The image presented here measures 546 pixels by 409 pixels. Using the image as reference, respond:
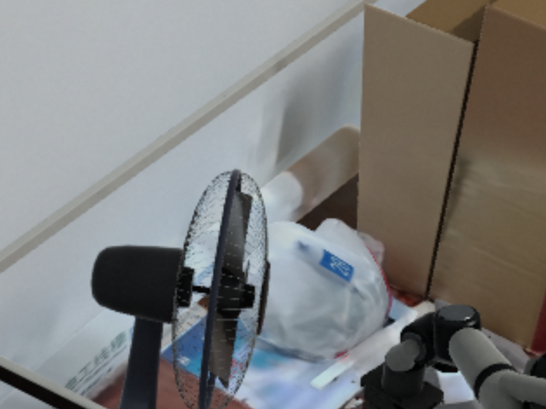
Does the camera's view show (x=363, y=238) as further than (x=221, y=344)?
Yes

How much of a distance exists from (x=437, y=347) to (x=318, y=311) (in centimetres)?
67.9

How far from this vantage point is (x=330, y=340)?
482.7cm

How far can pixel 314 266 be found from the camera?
486.9cm

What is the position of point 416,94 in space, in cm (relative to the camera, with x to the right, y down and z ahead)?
(22.6, -17.3, 488.5)

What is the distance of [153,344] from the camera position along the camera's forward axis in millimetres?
4440

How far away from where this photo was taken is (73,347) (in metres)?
4.691

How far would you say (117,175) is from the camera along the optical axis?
4.682 meters

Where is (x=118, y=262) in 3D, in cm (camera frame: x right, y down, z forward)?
(-21.6, 8.1, 435.2)

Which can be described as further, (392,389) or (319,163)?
(319,163)

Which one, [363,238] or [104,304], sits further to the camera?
[363,238]

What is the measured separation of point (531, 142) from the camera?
4801 millimetres

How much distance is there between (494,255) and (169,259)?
74.0 cm

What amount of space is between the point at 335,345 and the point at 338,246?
17.3 cm

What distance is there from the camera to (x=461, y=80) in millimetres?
4835

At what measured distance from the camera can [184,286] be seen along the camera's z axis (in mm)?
4361

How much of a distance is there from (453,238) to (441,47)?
0.315 metres
